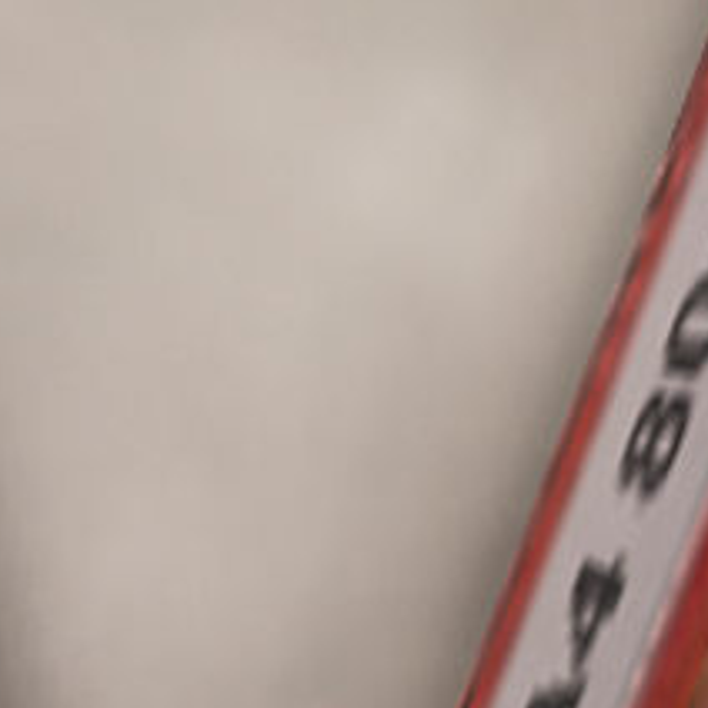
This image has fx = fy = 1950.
How far does the camera sit from the spot at (626, 626) in metres? Leave out the unit.
0.191

How far does the camera sit from the spot at (609, 335) in metres? Leave out the unit.
0.230

How far does the camera sit from the spot at (689, 589) in metres? Leave out the unit.
0.178

How far does the camera sit from the spot at (692, 452) in metres? Leave out the unit.
0.189

How far does the camera sit from the spot at (676, 382) in metres? Leave out the unit.
0.201

How far does the camera sit from the spot at (596, 459) in metres? Leave out the unit.
0.219

Distance, the spot at (626, 626) to the spot at (609, 335) in metres? Leave out the unit.
0.049

